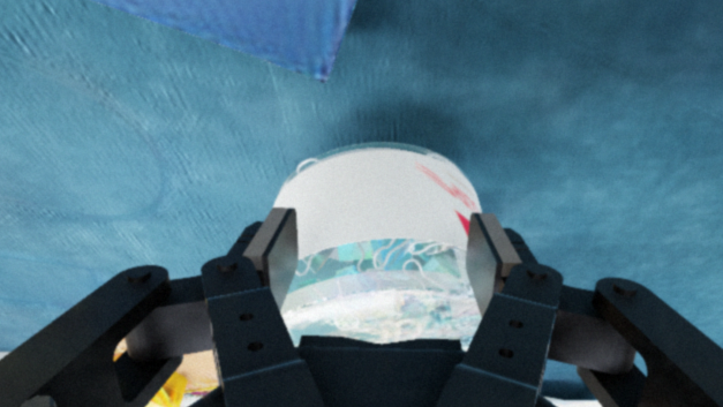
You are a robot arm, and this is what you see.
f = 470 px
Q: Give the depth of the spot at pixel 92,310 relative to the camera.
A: around 9.7 cm
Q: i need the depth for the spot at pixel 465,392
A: around 6.5 cm
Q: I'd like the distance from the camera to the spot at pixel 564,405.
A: around 41.2 cm
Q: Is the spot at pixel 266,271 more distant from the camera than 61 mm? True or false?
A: true
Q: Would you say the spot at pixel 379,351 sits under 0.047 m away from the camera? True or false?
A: false
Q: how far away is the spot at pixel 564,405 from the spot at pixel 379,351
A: around 40.3 cm
